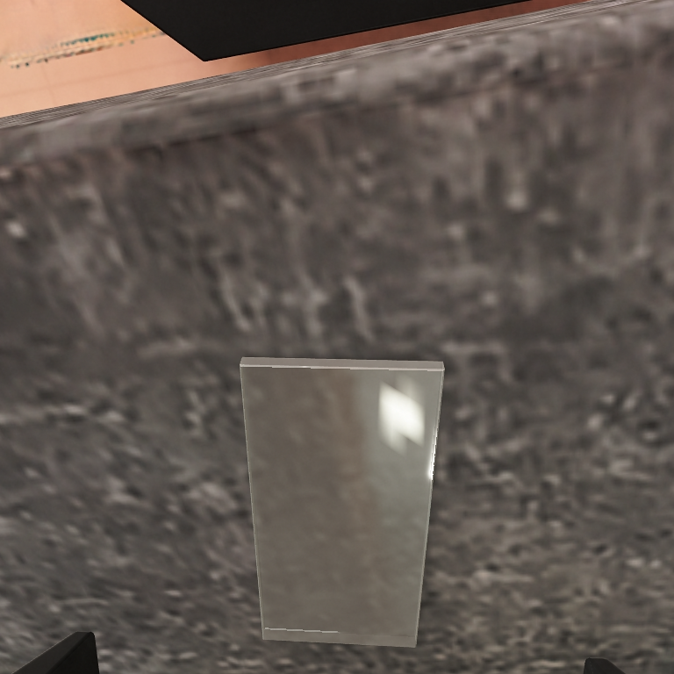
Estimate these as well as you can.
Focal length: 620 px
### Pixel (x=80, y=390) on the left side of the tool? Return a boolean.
true

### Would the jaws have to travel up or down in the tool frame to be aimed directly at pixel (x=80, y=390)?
You'd move up.

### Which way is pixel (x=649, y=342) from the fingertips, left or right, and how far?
I'd say 51 mm right.

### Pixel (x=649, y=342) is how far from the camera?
Its depth is about 101 mm.

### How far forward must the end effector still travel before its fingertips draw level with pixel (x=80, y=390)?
It's 24 mm.

